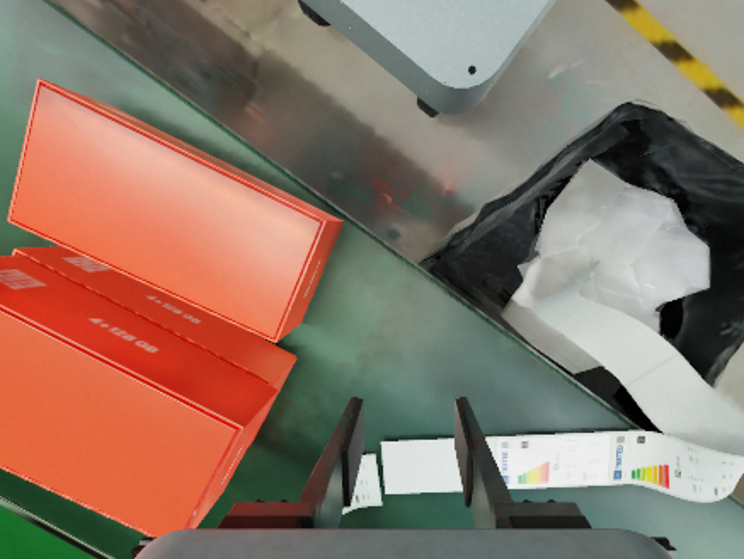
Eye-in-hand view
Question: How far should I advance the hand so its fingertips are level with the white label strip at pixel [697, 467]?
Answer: Only counting the approach direction, the white label strip at pixel [697, 467] is forward of the fingertip plane by 6.9 cm.

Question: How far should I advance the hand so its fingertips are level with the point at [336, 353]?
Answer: Only counting the approach direction, the point at [336, 353] is forward of the fingertip plane by 10.5 cm.

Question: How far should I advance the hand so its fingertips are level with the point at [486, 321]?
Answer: Only counting the approach direction, the point at [486, 321] is forward of the fingertip plane by 10.4 cm.

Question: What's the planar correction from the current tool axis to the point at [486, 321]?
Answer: To line the gripper up with the point at [486, 321] in its own frame, it should move 6.1 cm to the right and 3.4 cm up.

